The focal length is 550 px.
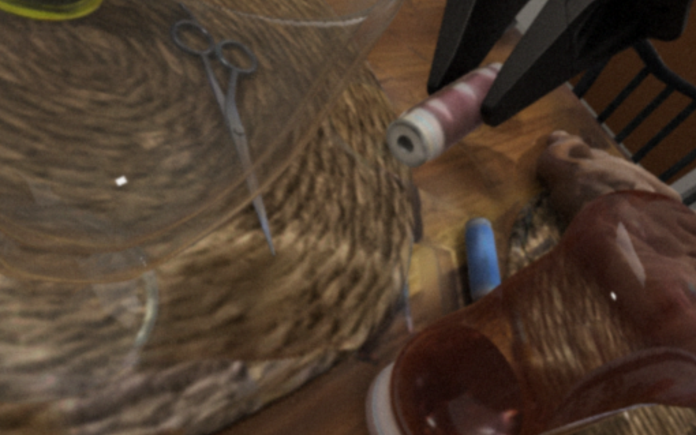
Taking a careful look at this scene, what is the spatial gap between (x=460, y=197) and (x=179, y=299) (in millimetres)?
198

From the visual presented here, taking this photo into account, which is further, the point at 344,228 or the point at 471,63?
the point at 344,228

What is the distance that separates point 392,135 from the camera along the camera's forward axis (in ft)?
0.527

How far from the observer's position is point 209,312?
0.215 metres

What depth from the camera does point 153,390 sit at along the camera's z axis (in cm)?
19.0

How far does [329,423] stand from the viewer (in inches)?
8.67

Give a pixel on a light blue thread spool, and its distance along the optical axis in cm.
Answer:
(482, 242), 30.8 cm

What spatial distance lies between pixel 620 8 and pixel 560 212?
22.3 centimetres

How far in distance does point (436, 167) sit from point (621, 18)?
0.183m

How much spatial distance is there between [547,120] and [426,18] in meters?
0.143

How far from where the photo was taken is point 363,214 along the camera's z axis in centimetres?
28.7

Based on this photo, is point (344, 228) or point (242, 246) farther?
point (344, 228)

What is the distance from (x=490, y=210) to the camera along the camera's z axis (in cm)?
35.8

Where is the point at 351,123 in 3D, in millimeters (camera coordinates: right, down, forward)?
(2, -56, 325)

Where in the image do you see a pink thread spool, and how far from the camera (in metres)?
[433,130], 0.155 metres

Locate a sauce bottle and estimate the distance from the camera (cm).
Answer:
(612, 315), 12.5 cm

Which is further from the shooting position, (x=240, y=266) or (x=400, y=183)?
(x=400, y=183)

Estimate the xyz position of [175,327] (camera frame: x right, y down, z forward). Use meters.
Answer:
(-0.062, 0.039, 0.205)

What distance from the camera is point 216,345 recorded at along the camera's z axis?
0.686 ft

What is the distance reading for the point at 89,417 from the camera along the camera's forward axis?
0.177 metres
